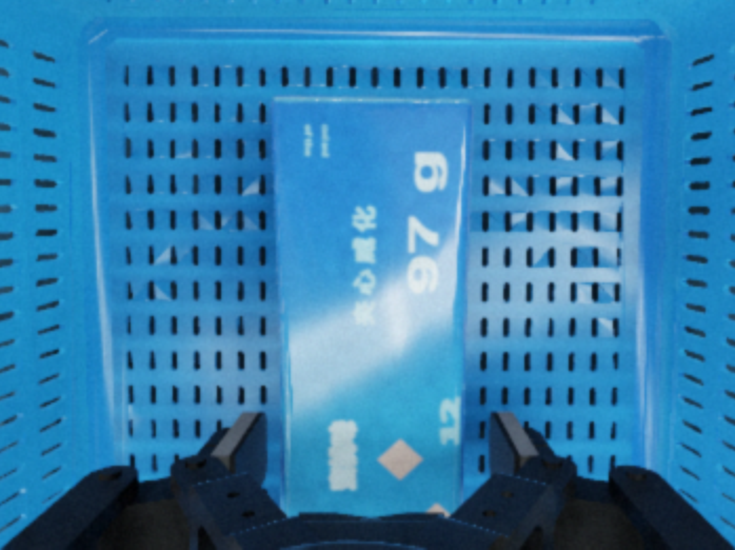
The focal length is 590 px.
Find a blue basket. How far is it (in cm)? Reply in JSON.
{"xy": [91, 298], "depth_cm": 19.9}
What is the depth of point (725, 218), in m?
0.174
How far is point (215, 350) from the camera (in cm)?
20.3
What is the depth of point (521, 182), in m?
0.200
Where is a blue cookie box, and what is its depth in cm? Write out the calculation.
Location: (382, 215)
Opposite edges: (277, 306), (467, 306)
Apparent span = 467 - 277 = 190 px
True span: about 5.0 cm
Distance = focal length * true span / apparent span = 590 * 5.0 / 190 = 15.5 cm
